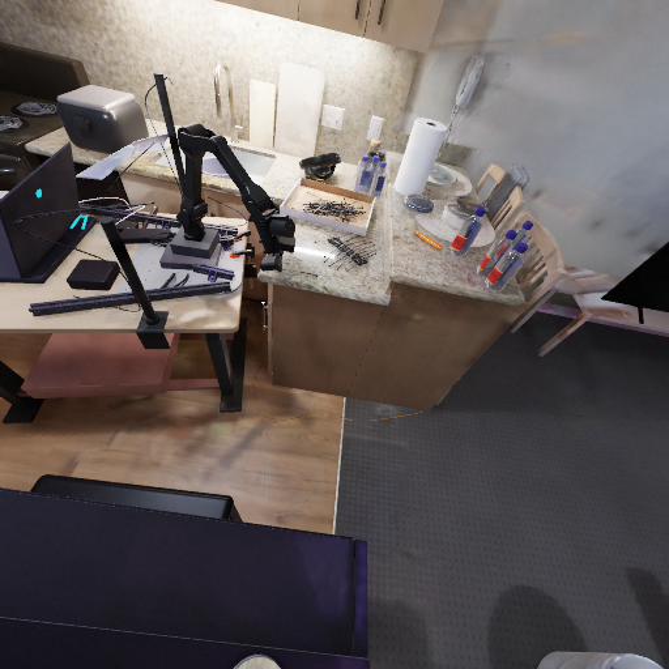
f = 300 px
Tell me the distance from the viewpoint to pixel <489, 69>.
4.9 ft.
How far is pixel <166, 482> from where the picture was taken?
4.5 ft.
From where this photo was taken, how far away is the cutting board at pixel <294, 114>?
5.4 ft.
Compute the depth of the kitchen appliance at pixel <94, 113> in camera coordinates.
4.2 ft.
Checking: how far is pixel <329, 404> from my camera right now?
5.7 ft.
